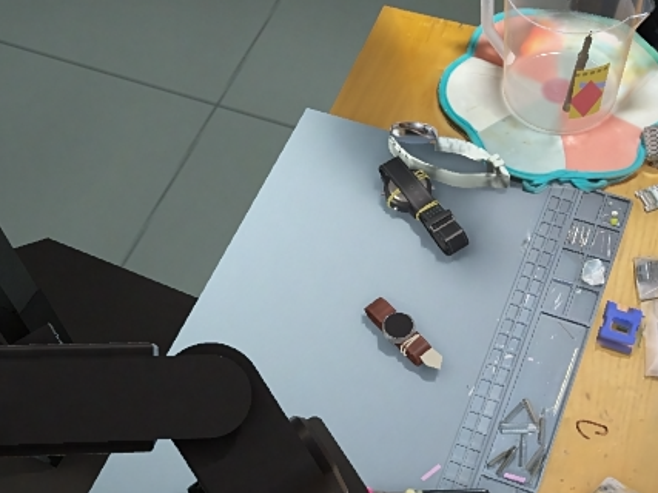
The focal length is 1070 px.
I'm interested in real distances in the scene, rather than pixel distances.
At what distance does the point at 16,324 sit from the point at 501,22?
85.9 cm

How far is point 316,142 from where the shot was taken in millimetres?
1029

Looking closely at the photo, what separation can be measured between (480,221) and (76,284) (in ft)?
3.847

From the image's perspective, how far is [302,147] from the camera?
1.027m

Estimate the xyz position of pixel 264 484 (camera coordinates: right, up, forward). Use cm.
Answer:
(-3.4, -12.6, 56.7)

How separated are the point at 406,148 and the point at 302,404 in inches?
10.99

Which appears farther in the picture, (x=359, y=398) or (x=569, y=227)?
(x=569, y=227)

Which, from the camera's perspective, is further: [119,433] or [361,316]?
[361,316]

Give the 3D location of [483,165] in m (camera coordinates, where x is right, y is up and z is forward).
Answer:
(0.145, 0.076, 0.997)

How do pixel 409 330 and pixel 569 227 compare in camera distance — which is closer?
pixel 409 330

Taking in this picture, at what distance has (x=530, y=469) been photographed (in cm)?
83.1

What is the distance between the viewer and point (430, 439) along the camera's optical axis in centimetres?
85.0

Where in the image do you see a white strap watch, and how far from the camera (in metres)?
[399, 130], 0.982 metres

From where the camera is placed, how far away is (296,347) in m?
0.907

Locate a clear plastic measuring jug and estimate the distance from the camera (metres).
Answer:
(544, 79), 0.942 metres

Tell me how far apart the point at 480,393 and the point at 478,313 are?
75 mm

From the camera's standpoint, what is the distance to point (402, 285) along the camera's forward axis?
3.056ft

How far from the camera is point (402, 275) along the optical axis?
93.8 cm

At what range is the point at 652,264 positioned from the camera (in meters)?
0.917
